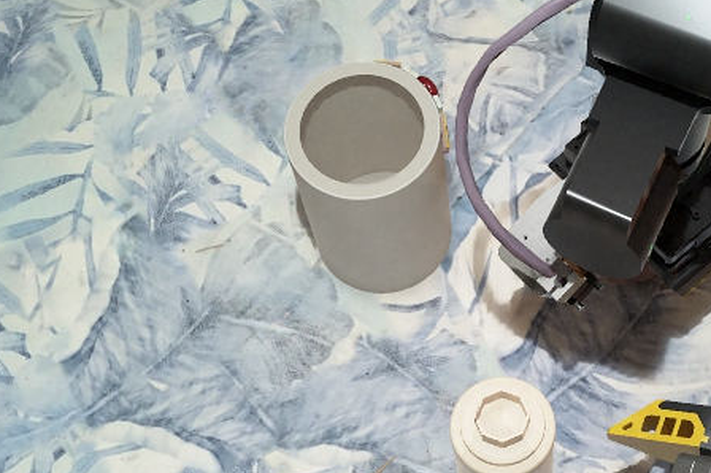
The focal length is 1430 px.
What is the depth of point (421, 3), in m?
1.081
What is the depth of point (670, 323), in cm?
98.1
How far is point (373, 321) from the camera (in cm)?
98.3
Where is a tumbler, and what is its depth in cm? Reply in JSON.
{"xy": [389, 172], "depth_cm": 102.1}
